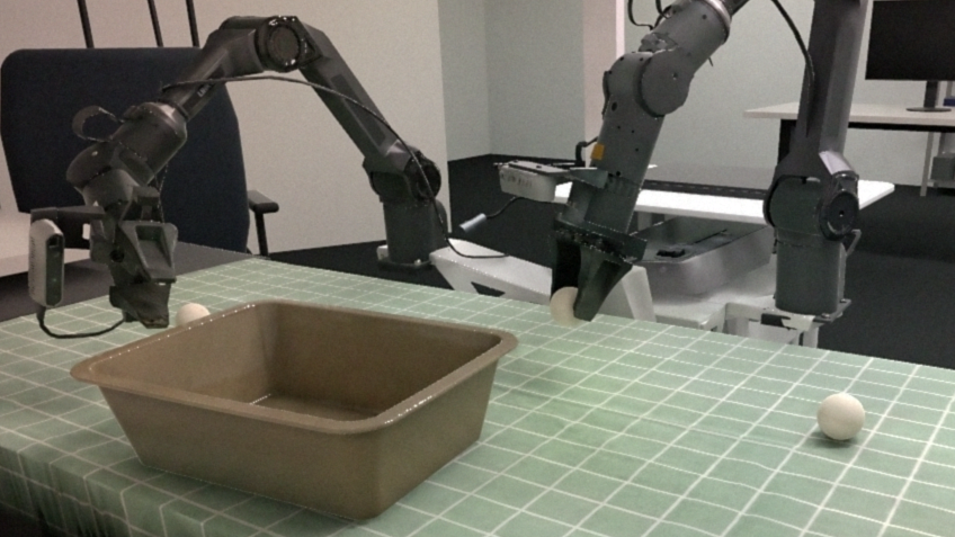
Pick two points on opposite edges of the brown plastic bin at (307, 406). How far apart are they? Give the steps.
Actual size ≈ 32.4 cm
Endpoints: (70, 371), (480, 432)
Size in pixels = √((480 - 70)² + (432 - 371)²) = 415 px
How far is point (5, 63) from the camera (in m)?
1.767
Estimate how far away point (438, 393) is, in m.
0.639
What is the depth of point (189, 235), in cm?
201.3
